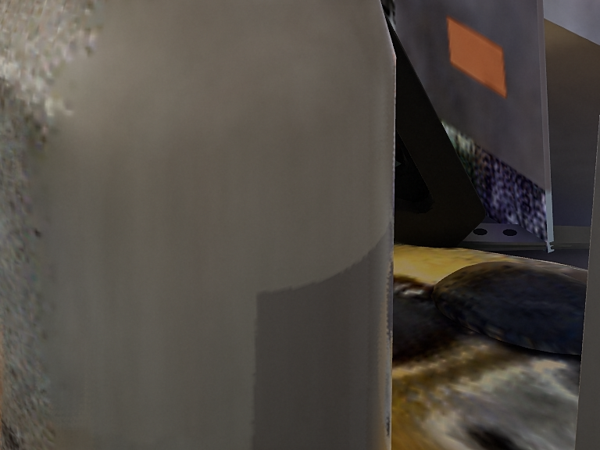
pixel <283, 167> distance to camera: 23.0 cm
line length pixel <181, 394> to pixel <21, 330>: 2.5 cm
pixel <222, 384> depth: 24.2 cm
